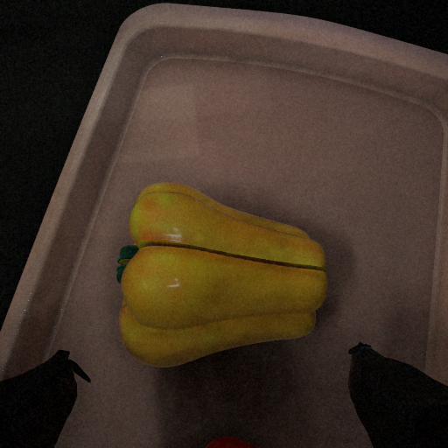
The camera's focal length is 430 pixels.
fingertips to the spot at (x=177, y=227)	3.5cm
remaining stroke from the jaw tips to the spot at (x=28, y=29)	12.5cm
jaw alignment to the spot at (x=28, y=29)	8.5cm left / 7.5cm up
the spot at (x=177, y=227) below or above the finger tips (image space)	above
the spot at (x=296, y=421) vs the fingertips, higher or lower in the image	lower
